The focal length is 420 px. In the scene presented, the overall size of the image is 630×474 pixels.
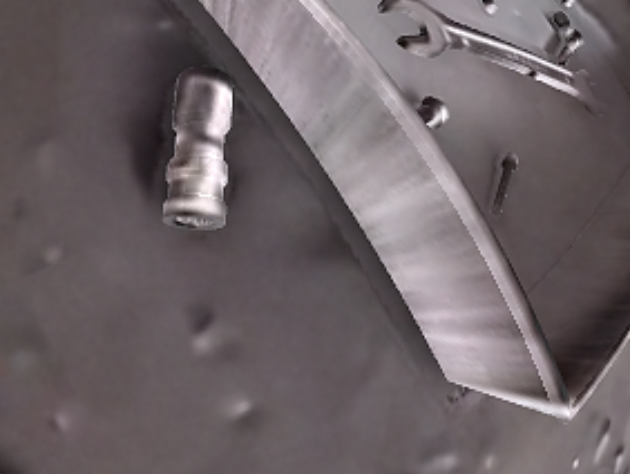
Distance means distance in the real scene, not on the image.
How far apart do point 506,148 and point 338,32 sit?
0.347ft

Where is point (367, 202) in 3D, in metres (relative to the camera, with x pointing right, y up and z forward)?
(0.015, 0.010, 0.120)

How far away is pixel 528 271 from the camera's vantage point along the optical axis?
0.15 meters

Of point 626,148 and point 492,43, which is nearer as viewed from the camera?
point 492,43

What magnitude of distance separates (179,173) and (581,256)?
0.15 meters

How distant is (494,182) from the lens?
155 mm

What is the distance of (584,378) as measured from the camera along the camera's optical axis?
8.9 centimetres

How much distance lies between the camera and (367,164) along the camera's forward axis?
0.357 feet

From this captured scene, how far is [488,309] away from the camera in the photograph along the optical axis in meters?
0.10

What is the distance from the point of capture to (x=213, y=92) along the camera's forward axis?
0.361 feet

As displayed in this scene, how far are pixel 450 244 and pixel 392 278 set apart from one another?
38 millimetres

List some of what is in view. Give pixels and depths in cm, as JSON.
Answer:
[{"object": "silver spanner", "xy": [441, 36], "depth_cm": 15.7}, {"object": "larger silver socket", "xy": [204, 141], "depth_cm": 10.8}, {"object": "grey metal tray", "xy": [503, 296], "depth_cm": 8.6}]

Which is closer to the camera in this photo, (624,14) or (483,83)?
(483,83)

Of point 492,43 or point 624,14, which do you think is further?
point 624,14

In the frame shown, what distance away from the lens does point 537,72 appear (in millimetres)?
175

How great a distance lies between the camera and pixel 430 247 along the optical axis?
0.10 meters

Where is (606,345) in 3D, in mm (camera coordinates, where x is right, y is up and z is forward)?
(81, -27, 95)

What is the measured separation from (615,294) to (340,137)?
10.1cm
